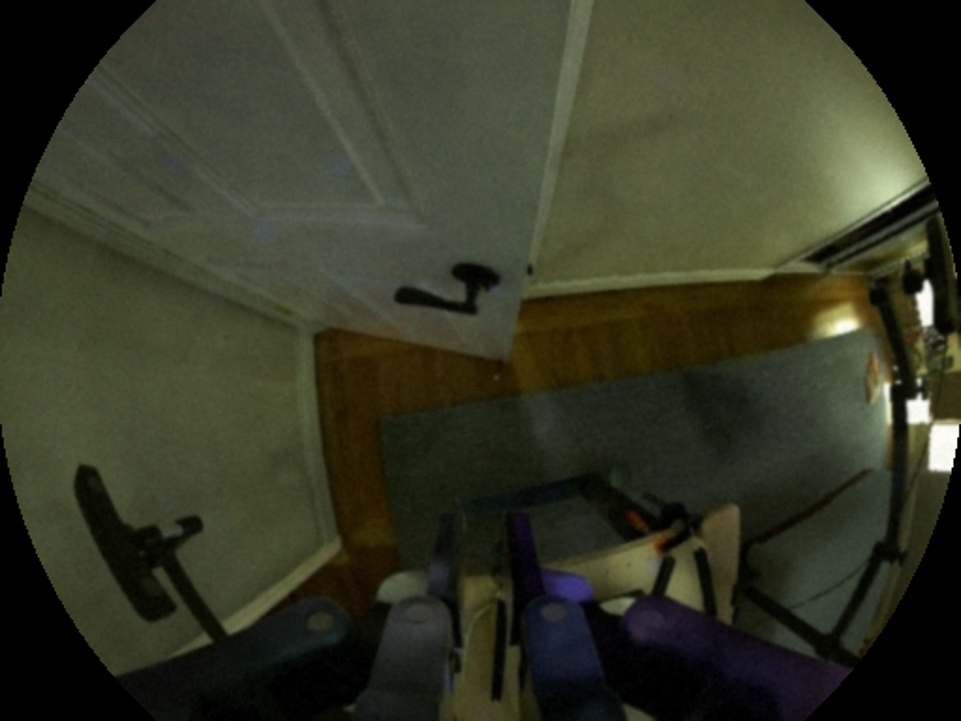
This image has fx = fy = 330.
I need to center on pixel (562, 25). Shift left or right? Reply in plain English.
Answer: To reach pixel (562, 25), the hand has to go right.
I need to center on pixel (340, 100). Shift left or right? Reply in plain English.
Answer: To reach pixel (340, 100), the hand has to go left.
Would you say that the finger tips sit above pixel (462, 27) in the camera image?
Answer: Nope.
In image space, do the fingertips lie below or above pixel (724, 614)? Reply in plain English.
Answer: The fingertips appear above pixel (724, 614) in the image.
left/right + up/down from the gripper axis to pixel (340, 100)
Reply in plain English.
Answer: The sideways and vertical offset from the gripper's axis to pixel (340, 100) is 0.091 m to the left and 0.214 m up.
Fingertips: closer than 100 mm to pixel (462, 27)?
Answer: nope
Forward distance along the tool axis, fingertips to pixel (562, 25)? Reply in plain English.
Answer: Pixel (562, 25) lies ahead of the gripper tips, along the gripper axis, by 0.015 m.
